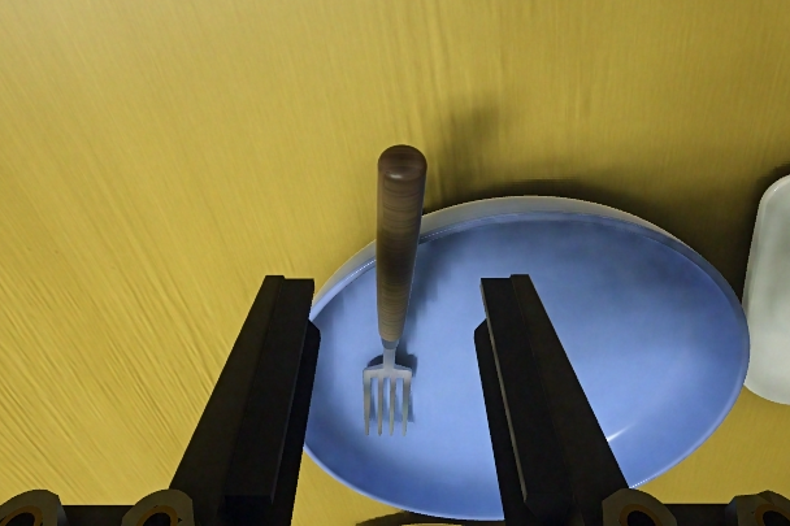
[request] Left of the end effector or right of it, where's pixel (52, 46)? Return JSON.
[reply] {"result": "left"}
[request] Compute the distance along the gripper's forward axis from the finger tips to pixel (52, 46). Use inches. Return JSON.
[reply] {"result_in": 3.3}
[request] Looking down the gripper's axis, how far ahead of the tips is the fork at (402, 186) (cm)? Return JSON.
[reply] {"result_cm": 2.0}
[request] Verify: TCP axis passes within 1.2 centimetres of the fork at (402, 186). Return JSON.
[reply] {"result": false}
